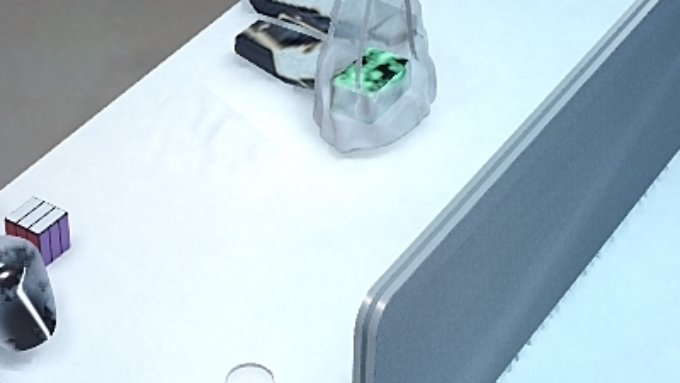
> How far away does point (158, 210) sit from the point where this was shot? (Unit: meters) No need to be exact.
2.3
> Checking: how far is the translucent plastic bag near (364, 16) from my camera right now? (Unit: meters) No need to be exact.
2.3
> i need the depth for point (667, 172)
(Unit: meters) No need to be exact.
2.4
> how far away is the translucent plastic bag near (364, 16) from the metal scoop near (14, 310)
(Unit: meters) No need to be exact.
0.6
